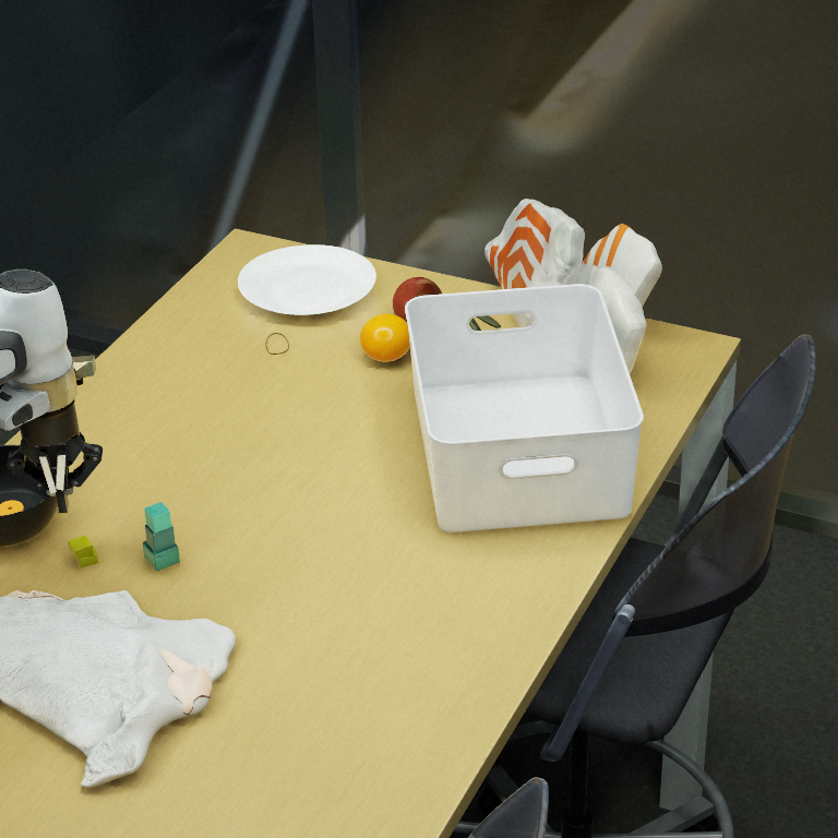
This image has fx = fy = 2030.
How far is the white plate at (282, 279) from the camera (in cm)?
332.4
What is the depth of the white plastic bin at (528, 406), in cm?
285.5
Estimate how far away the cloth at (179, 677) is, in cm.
251.1
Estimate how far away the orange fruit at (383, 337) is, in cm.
317.2
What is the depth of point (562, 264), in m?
3.071
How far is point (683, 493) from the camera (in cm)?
333.0
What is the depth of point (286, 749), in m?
2.471
